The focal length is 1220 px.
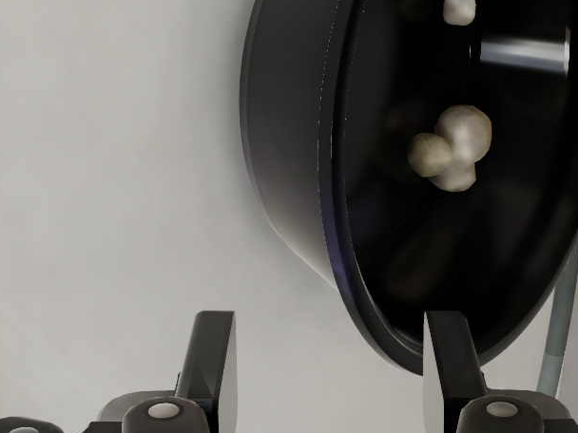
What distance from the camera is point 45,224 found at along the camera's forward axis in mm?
315

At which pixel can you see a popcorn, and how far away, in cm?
[468,137], 43.3 cm

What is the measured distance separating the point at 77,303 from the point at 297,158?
71 millimetres

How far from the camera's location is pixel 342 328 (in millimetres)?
434

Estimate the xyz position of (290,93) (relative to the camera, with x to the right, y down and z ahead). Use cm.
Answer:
(0.0, -3.4, 33.5)

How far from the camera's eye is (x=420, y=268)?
0.429m

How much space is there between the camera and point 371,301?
1.127 ft

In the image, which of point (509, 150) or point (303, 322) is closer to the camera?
point (303, 322)

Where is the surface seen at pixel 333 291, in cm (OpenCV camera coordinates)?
(1.5, 2.6, 42.4)

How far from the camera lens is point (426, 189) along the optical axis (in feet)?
1.485

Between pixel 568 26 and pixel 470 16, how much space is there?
0.146 ft

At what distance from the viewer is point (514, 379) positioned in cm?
55.5

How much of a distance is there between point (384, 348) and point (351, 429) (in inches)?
4.29

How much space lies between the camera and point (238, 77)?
14.27 inches

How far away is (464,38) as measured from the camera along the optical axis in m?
0.452

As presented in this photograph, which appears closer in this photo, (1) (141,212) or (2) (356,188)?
(1) (141,212)

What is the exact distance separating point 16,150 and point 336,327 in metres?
0.162
